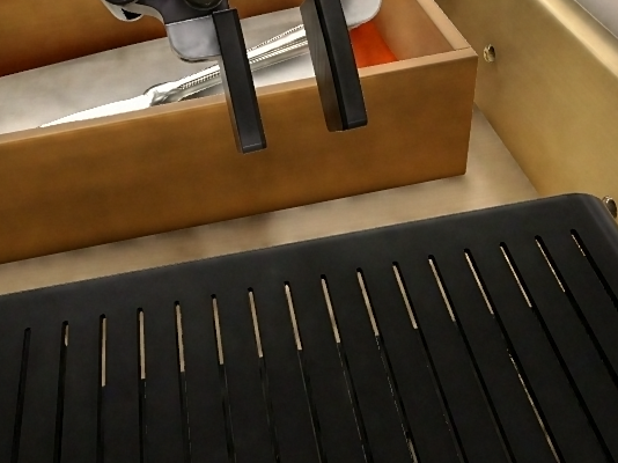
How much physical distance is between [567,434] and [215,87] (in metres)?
0.241

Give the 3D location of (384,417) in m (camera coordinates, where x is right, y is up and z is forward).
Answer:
(0.017, -0.042, 0.163)

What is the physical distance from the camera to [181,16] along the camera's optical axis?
17.1cm

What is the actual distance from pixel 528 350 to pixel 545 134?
0.126 m

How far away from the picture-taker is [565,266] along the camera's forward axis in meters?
0.187

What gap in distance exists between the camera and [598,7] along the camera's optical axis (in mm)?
240

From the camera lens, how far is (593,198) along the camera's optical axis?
0.670 feet

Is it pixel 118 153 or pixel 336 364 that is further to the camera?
pixel 118 153

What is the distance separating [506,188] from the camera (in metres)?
0.293

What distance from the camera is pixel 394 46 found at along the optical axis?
1.112 feet

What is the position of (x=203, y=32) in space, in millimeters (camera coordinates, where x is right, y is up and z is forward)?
(-28, 52, 172)

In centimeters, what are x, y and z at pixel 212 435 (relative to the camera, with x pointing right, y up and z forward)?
(-2.3, -4.6, 16.1)

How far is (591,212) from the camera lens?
0.199 m

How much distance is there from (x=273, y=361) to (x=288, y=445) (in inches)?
0.82

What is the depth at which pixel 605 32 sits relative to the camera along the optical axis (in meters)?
0.233

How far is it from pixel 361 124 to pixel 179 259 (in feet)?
0.402

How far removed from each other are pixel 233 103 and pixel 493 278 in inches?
3.24

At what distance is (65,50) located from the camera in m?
0.367

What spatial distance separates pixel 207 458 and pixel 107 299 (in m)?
0.053
